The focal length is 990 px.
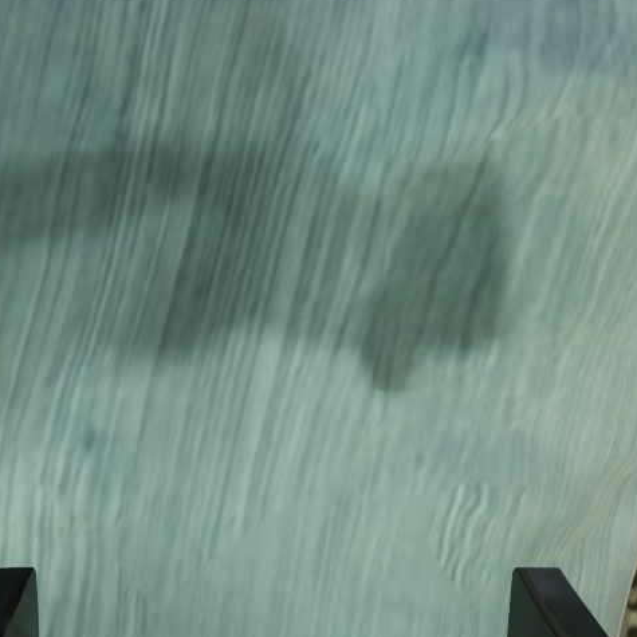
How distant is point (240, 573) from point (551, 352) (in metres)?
0.093

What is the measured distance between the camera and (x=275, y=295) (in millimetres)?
236

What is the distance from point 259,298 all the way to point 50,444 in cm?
6.0

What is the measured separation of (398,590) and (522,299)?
0.251 feet

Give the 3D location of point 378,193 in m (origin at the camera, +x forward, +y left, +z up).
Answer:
(0.229, -0.014, 0.028)

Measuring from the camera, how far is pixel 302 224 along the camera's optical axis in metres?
0.234

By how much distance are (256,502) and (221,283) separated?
5.4 centimetres

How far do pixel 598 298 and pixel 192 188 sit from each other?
0.102 meters

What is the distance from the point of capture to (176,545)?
0.781 feet

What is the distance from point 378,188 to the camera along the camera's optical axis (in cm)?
22.9

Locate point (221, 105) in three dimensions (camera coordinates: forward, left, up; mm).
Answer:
(236, 23, 51)

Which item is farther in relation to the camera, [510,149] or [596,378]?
[596,378]

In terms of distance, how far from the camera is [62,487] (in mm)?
230

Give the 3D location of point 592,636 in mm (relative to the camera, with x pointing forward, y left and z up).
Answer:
(130, -35, -41)

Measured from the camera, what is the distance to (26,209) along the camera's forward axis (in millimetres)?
228

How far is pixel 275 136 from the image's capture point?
236 millimetres

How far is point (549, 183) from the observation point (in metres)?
0.236

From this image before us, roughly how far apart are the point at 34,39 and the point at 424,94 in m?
0.093

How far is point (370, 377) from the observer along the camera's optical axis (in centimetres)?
23.3

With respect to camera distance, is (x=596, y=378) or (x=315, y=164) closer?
(x=315, y=164)
